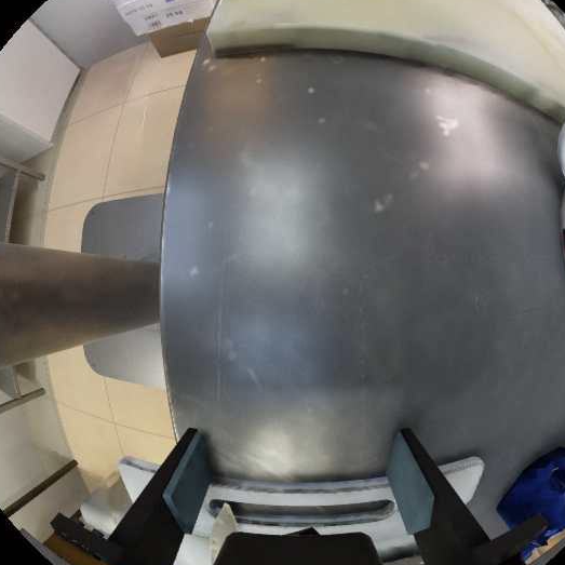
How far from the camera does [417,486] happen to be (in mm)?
62

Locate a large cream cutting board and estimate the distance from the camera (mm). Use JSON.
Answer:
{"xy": [296, 14], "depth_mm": 79}

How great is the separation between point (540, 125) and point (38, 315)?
0.494 m

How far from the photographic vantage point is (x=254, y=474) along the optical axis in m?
0.100

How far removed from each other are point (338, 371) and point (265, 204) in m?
0.072

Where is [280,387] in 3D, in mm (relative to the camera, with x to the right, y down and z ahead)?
(-1, 42, 98)

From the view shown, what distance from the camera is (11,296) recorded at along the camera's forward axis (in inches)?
6.63

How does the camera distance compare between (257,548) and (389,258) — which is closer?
(257,548)

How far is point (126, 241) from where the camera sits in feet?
2.086

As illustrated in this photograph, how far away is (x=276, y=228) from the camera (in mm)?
98

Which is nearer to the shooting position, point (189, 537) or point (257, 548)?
point (257, 548)

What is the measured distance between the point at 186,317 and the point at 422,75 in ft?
0.555

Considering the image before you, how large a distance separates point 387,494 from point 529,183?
17.9 cm

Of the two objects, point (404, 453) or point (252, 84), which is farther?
point (252, 84)

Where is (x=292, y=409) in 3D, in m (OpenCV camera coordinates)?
(0.003, 0.052, 0.098)

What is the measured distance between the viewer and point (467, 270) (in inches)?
3.64

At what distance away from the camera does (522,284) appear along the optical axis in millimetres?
90

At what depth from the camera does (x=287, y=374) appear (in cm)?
9.8
